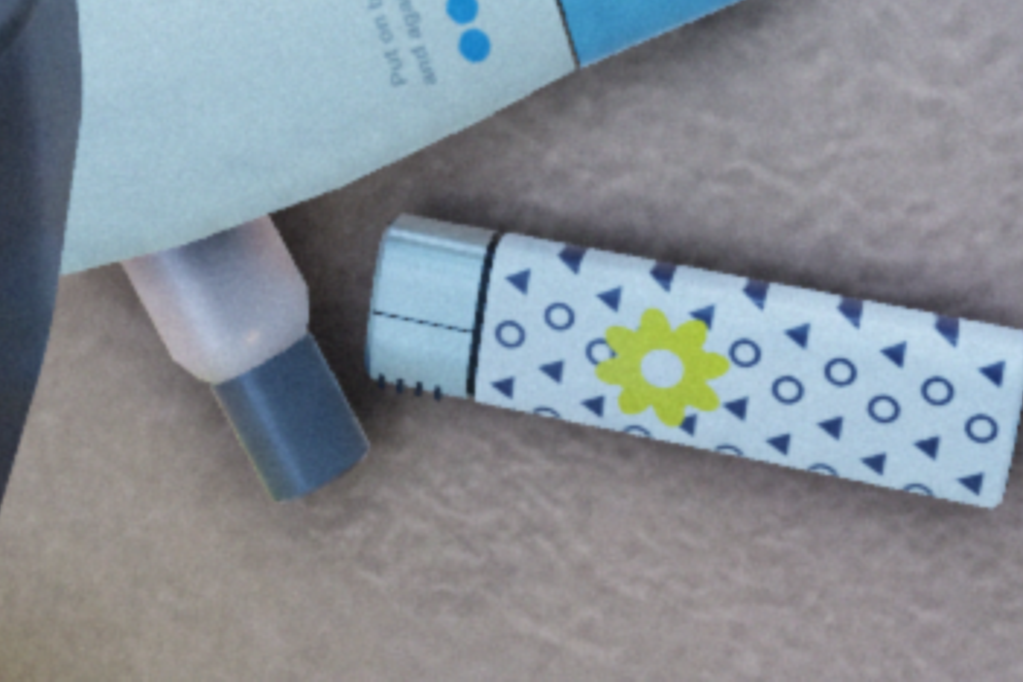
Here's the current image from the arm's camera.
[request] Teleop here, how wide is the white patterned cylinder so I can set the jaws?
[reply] The true width of the white patterned cylinder is 0.023 metres.
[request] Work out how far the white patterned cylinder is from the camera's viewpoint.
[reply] The camera's distance to the white patterned cylinder comes out to 0.266 metres.
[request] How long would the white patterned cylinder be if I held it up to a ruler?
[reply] In real life, the white patterned cylinder is about 0.084 metres long.
